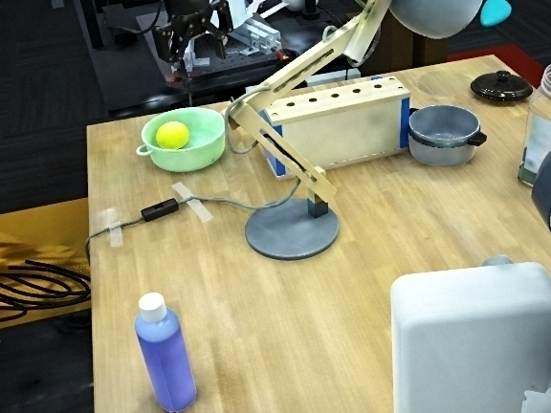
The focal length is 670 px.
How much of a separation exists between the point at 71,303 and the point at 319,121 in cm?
124.5

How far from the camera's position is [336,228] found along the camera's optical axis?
3.436ft

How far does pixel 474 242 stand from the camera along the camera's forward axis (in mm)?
1005

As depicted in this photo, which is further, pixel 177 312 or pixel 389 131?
pixel 389 131

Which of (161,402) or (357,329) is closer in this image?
(161,402)

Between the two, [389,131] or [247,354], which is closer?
[247,354]

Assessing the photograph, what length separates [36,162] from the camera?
2.771 m

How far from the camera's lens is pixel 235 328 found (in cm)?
90.7

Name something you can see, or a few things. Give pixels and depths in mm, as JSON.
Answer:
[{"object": "yellow ball", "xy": [165, 133], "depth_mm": 1249}, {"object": "inline rocker switch", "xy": [161, 210], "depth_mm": 1112}, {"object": "black pot lid", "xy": [501, 84], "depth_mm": 1343}, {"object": "grey pot", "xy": [453, 124], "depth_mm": 1236}]

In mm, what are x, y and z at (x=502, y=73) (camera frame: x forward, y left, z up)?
(1348, -460, 270)

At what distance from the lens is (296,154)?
3.152 feet

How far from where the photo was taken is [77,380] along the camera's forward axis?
6.034 ft

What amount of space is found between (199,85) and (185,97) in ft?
0.150

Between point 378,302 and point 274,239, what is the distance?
0.201 meters

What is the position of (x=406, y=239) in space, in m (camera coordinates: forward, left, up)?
(1.024, -0.200, -0.051)

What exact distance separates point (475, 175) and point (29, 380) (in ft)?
4.409

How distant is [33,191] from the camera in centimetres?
259.8

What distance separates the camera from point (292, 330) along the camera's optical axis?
0.895 m
